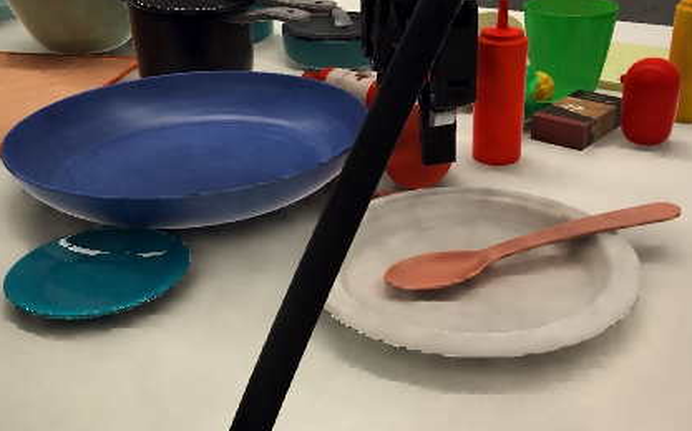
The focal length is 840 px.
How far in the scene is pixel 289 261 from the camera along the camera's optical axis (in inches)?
19.02

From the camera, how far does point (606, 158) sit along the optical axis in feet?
1.98

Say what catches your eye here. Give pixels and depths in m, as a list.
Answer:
- pink utensil (438, 274): 0.453 m
- blue plate (209, 153): 0.624 m
- red squeeze bottle (495, 95): 0.572 m
- small teal plate (138, 272): 0.472 m
- black cookware (211, 0): 0.718 m

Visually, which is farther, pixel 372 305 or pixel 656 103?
pixel 656 103

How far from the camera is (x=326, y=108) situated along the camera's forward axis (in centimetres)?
65.3

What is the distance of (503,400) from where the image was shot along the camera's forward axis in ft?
1.20

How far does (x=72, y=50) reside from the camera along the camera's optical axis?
882mm

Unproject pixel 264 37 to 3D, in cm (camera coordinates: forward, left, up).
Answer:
(91.8, 8.9, 19.5)

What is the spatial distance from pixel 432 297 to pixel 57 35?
590 millimetres

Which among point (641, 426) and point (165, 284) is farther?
point (165, 284)

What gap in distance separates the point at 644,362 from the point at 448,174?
0.23 meters

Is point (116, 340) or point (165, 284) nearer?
point (116, 340)

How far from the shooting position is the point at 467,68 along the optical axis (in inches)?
18.86

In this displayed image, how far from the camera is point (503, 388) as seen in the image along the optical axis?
372mm

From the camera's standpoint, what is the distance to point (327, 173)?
1.718 ft

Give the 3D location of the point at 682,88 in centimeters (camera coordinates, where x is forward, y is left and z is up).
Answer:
(64.6, -26.2, 9.9)

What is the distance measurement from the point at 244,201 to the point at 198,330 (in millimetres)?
96

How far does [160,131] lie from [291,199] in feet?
0.64
